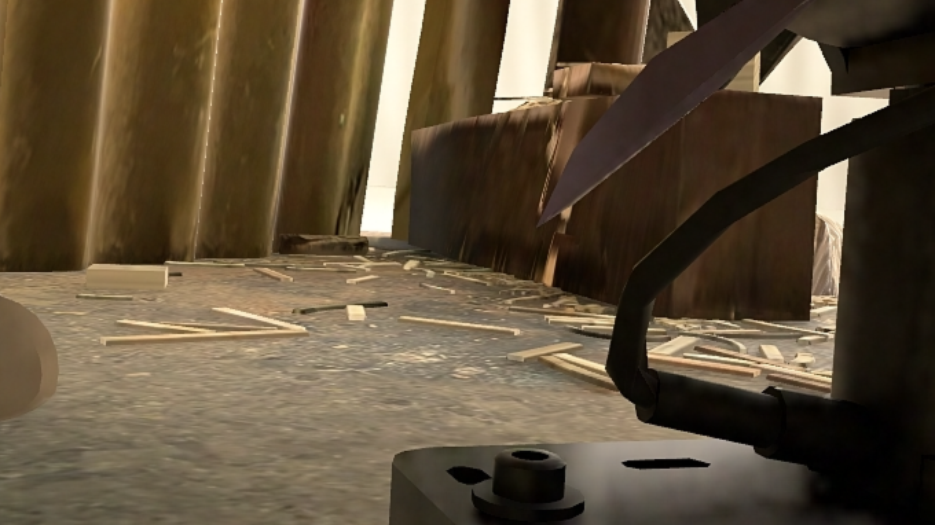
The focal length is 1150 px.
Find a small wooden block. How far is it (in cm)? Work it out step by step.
Position in the image: (150, 272)
Edge pixels: (86, 275), (167, 278)
Size in the image = sqrt((167 - 86)^2 + (278 - 275)^2) = 81 px
True size: about 3.7 cm
Depth = focal length * true size / size in the image = 1150 * 3.7 / 81 = 52.5 cm
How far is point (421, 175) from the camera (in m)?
0.887
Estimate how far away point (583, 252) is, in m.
0.608
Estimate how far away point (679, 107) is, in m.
0.126
